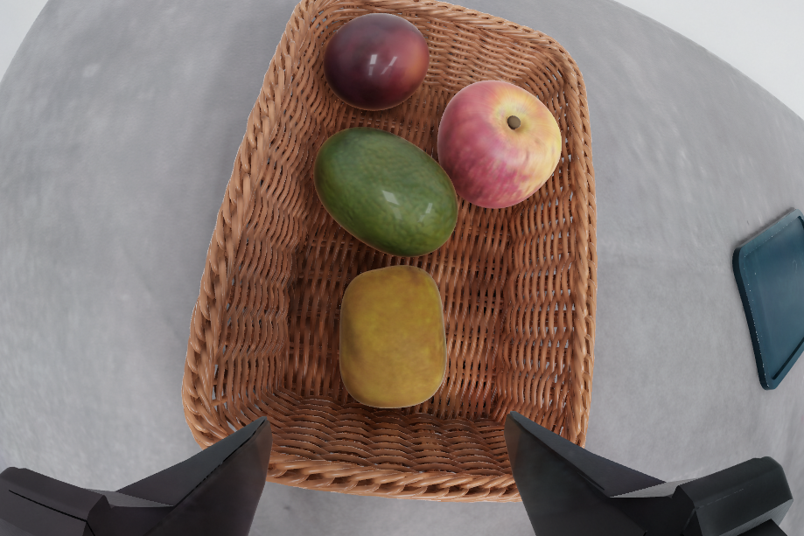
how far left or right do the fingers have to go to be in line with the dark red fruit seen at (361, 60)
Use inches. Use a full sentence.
Relative to the jaws, the side-to-side position of the dark red fruit seen at (361, 60) is 0.5 inches left.

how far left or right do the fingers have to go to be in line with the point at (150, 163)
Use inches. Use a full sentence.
Relative to the jaws, the side-to-side position of the point at (150, 163) is 6.4 inches left.

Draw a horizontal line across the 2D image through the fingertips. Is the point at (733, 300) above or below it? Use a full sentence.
In the 2D image, the point at (733, 300) is above the fingertips.

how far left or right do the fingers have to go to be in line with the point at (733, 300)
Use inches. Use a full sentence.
Relative to the jaws, the side-to-side position of the point at (733, 300) is 13.7 inches right.

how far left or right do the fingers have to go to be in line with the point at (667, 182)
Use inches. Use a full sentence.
Relative to the jaws, the side-to-side position of the point at (667, 182) is 10.5 inches right.

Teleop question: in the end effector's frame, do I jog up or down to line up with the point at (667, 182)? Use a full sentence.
To aim directly at the point at (667, 182), the end effector must shift, in its own frame, up.

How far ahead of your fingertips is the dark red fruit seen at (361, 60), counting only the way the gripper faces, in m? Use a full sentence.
Looking down the gripper's axis, the fingertips are behind the dark red fruit seen at (361, 60) by 0.116 meters.

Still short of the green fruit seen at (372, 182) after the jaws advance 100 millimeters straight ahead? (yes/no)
No

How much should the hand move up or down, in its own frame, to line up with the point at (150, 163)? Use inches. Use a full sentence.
The TCP, moving up or down in the gripper's frame to center on the point at (150, 163), needs to go 4.0 inches up.

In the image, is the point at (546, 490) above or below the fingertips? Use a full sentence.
The point at (546, 490) appears below the fingertips in the image.

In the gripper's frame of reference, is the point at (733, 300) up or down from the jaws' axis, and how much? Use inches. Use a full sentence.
The TCP, moving up or down in the gripper frame to center on the point at (733, 300), needs to go 0.4 inches down.

